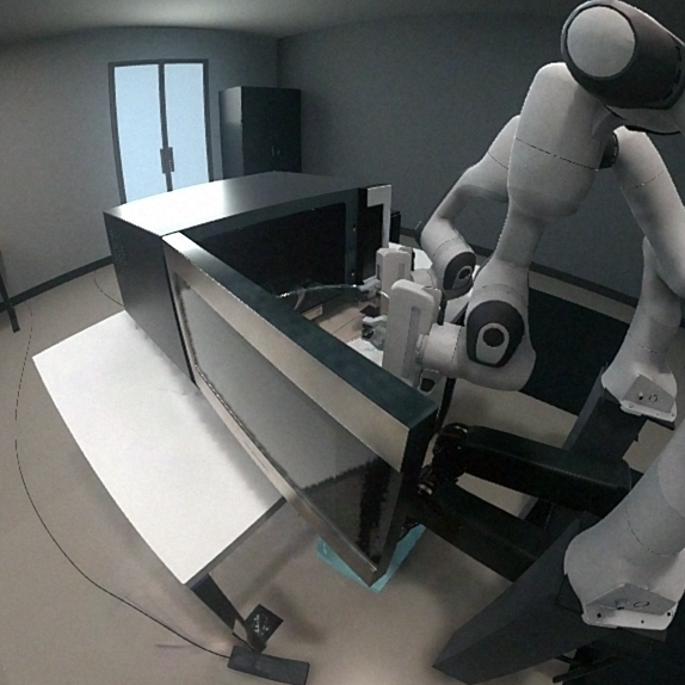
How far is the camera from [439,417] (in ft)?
5.137

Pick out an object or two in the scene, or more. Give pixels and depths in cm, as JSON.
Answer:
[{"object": "black rectangular block", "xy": [251, 659], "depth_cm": 75.9}]

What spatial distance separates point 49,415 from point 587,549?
7.497 feet

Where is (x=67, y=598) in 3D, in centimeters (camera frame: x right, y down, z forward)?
(-96.6, 91.7, 81.1)

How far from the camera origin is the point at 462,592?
981 mm

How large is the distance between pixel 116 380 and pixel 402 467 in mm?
729

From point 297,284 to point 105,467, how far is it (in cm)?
67.1

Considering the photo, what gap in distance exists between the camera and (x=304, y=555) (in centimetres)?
111.4

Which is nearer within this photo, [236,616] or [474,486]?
[236,616]

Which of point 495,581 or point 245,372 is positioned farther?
point 495,581

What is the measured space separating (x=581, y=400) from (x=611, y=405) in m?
1.323

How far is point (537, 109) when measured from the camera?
29.9 cm

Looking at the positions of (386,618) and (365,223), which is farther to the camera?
(386,618)

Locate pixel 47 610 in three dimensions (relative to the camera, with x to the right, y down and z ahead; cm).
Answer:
(-103.6, 96.1, 74.3)

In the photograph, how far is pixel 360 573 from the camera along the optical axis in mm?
374

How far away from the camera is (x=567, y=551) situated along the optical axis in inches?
15.69

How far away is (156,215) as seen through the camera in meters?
0.650

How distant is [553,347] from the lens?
2.203 m
